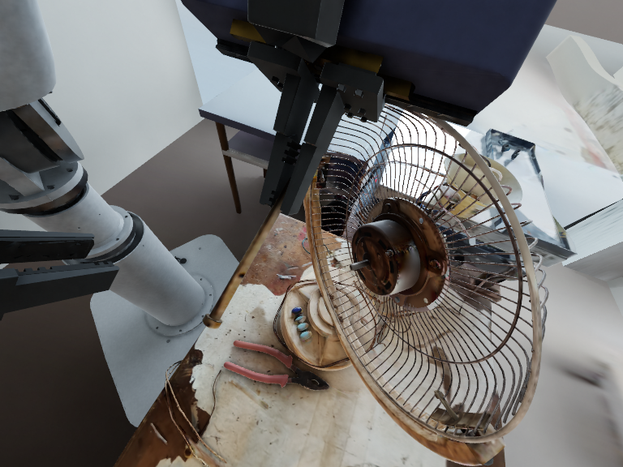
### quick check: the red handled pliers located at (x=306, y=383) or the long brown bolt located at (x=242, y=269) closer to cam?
the long brown bolt

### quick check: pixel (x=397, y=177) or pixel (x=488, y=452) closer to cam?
pixel (x=488, y=452)

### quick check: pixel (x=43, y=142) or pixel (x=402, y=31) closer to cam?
pixel (x=402, y=31)

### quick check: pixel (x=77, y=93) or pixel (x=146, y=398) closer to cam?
pixel (x=146, y=398)

